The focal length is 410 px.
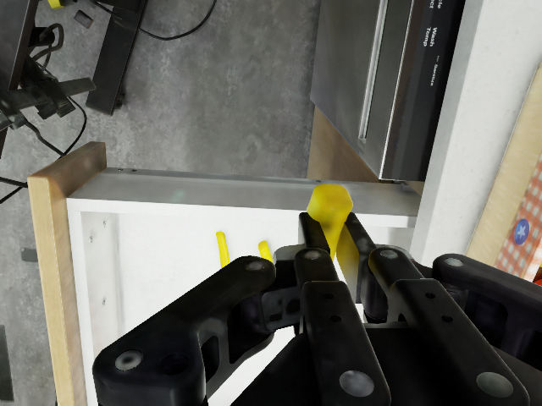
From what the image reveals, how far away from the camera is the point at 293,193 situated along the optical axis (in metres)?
0.46

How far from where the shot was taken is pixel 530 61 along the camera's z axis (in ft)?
1.00

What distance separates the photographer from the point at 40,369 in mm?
1446

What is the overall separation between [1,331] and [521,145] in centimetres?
161.9

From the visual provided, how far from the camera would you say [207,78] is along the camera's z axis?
1.13 m

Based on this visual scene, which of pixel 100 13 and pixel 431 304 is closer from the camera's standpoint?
pixel 431 304

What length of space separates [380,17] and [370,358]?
44.9cm

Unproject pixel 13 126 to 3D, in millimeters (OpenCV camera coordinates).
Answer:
(-243, -73, 385)

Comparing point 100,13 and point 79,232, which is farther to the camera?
point 100,13

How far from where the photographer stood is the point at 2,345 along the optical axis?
4.602 feet

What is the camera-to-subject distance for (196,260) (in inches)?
20.89

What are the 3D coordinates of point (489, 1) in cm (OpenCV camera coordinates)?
(15.5, -14.3, 28.8)

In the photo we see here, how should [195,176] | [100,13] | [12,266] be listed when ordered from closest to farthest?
[195,176] < [100,13] < [12,266]

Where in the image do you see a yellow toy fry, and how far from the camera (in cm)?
[329,215], 15.4 cm

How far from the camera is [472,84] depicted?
1.011ft

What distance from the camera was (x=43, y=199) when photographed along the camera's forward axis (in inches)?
14.30

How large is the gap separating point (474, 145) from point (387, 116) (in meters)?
0.09

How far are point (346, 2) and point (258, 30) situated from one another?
0.50 metres
